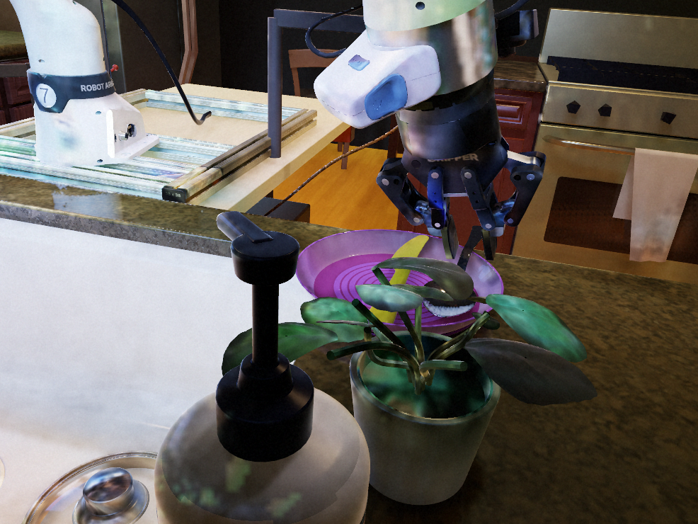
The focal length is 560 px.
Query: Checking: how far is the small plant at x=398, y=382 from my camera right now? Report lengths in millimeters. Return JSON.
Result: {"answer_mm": 307}
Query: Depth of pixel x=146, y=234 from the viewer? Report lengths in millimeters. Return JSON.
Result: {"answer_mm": 616}
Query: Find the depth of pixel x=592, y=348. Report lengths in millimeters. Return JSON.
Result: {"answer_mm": 454}
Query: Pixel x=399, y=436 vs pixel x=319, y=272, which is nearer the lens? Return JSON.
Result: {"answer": "pixel x=399, y=436"}
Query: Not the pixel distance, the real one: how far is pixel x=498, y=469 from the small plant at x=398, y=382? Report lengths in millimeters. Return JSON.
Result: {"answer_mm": 87}
